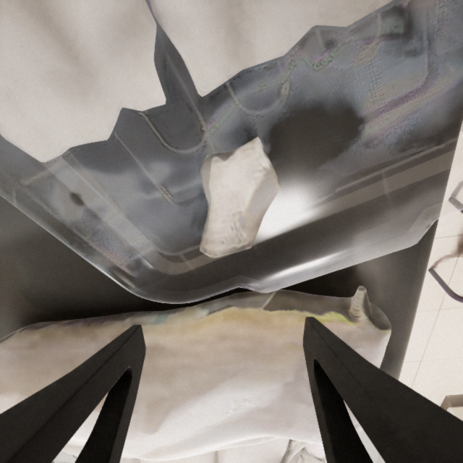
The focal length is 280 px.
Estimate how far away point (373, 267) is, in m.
0.23
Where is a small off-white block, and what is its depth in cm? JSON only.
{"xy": [237, 193], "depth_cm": 15.6}
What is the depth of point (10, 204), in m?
0.20
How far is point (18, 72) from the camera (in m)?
0.12
